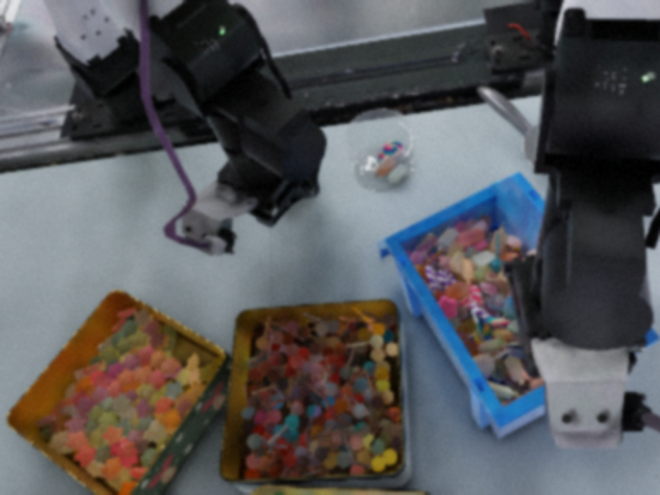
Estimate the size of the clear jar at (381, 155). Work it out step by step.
Physical size: about 10.3 cm
Endpoints: (373, 110), (389, 192)
Apparent size = sqrt((389 - 373)^2 + (192 - 110)^2) = 84 px
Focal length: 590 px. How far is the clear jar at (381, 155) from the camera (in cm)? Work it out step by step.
Distance = focal length * physical size / apparent size = 590 * 10.3 / 84 = 72.3 cm
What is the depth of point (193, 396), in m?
0.608
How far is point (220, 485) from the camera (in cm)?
57.3
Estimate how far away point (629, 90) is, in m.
0.299
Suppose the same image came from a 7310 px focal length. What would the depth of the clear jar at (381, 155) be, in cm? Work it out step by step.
Distance = focal length * physical size / apparent size = 7310 * 10.3 / 84 = 896.3 cm
